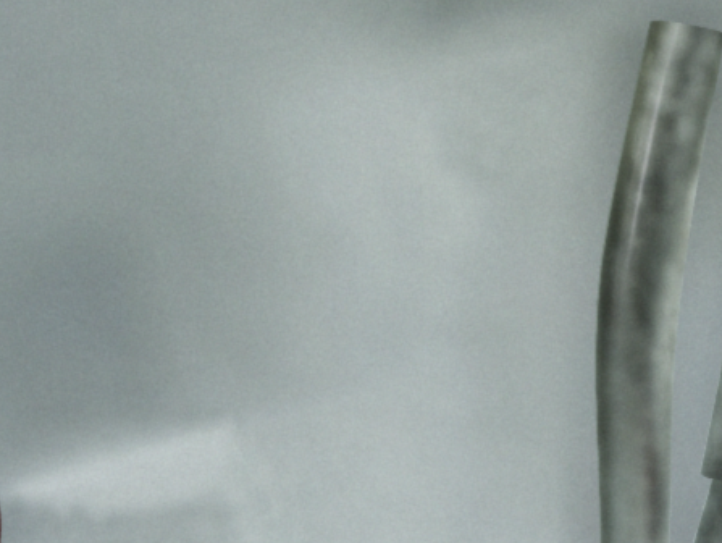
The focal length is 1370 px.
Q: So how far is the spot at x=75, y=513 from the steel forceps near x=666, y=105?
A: 3.3 in
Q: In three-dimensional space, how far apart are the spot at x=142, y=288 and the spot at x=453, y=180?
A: 1.5 in
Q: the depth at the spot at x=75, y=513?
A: 6.5 in
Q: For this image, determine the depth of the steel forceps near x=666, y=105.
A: 5.8 in
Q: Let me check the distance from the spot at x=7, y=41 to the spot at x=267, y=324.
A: 1.7 in
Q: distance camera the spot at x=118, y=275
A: 6.3 in
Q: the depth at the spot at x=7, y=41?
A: 6.1 in
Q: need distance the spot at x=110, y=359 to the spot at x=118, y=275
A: 0.4 in
